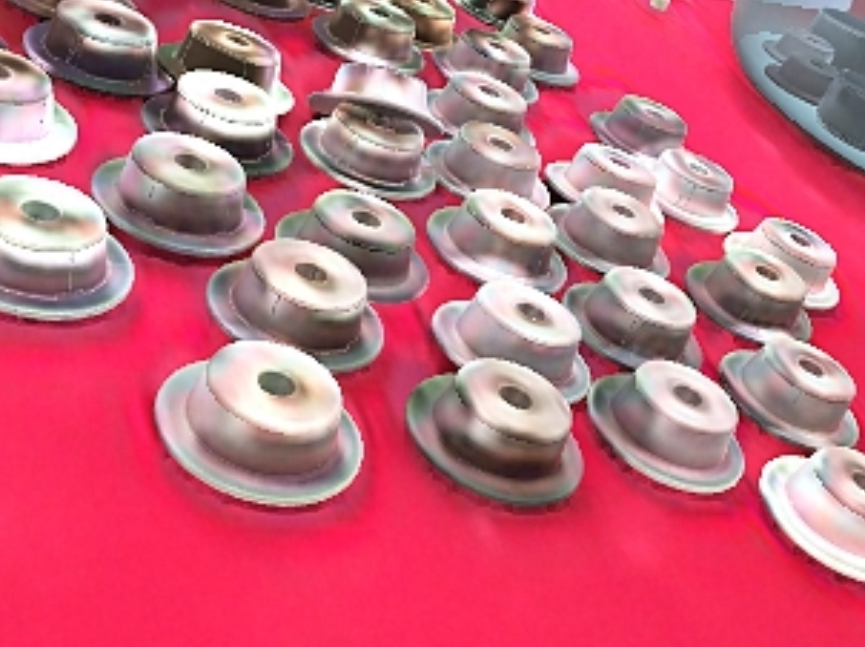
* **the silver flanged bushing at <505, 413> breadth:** 33 mm
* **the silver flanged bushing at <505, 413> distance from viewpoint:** 189 mm
